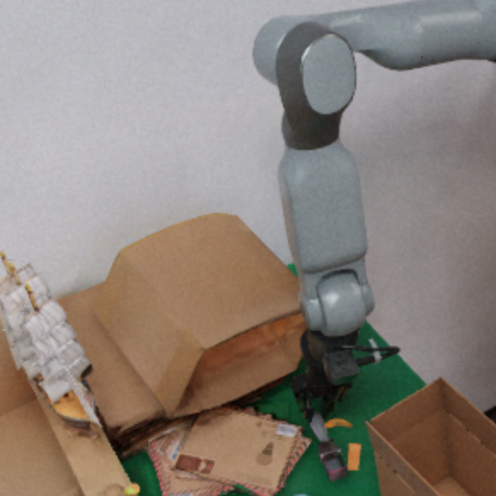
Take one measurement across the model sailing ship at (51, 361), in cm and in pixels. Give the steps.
Real size ≈ 25.3 cm
Endpoints: (6, 274), (90, 436)
Size in pixels = √((90 - 6)² + (436 - 274)²) = 182 px
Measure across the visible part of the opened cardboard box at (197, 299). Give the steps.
Real size ≈ 30.8 cm
Endpoints: (162, 228), (245, 395)
Size in pixels = √((245 - 162)² + (395 - 228)²) = 186 px
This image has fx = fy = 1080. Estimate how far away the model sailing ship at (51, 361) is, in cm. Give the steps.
Distance = focal length · real size / size in pixels = 1080 · 25.3 / 182 = 150.1 cm
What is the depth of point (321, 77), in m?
1.278
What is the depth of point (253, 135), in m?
1.902
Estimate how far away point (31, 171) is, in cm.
174.0
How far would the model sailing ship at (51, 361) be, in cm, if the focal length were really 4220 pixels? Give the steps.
Distance = focal length · real size / size in pixels = 4220 · 25.3 / 182 = 586.6 cm
